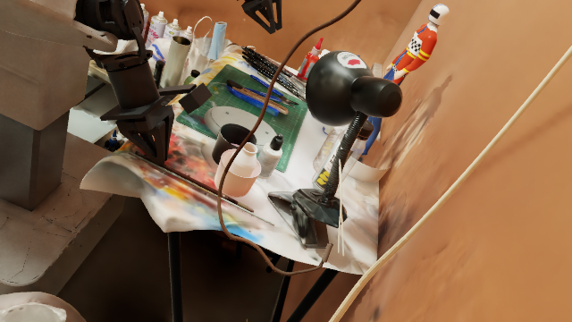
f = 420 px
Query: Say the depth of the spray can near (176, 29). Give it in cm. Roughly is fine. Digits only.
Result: 176
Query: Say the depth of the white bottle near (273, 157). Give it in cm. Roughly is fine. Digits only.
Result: 70
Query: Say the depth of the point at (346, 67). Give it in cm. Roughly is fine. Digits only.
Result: 58
